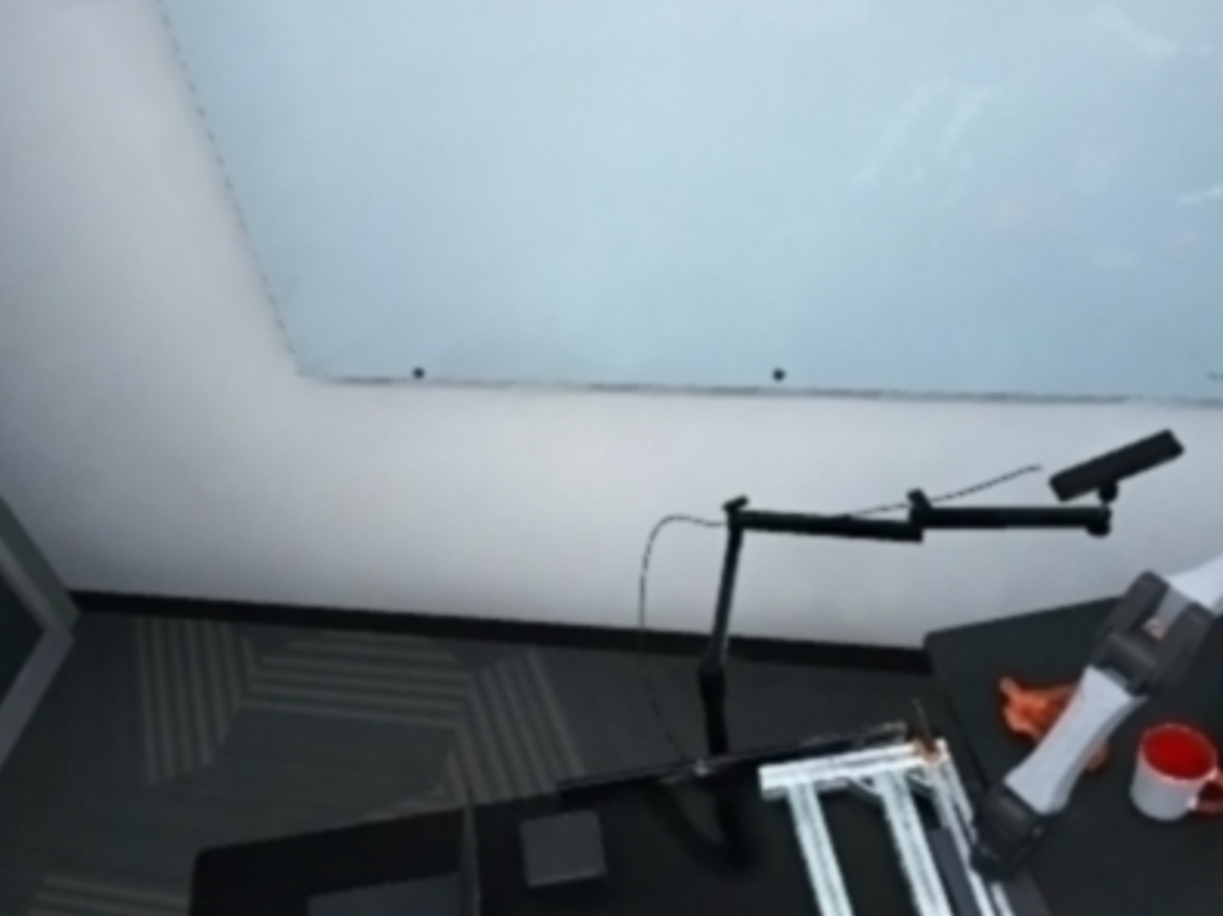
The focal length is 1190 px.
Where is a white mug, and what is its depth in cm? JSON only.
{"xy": [1175, 787], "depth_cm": 155.5}
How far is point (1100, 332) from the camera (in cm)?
199.0
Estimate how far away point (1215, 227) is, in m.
1.807
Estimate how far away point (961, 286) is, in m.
1.987
